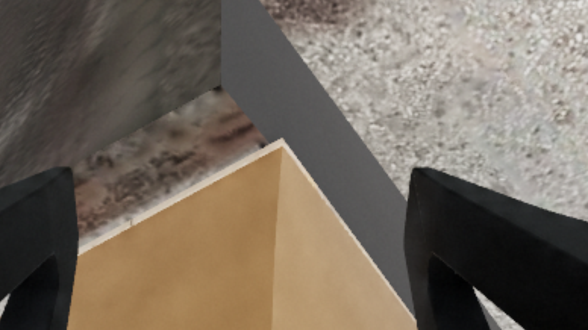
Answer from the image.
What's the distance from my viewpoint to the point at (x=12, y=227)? 89 mm
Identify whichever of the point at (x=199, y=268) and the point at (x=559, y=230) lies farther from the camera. the point at (x=199, y=268)
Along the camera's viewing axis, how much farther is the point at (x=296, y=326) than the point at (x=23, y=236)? 356 mm
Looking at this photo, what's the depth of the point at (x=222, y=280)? 484 mm
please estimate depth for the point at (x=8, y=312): 107 mm
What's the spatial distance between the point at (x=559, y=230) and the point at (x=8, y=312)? 69 mm
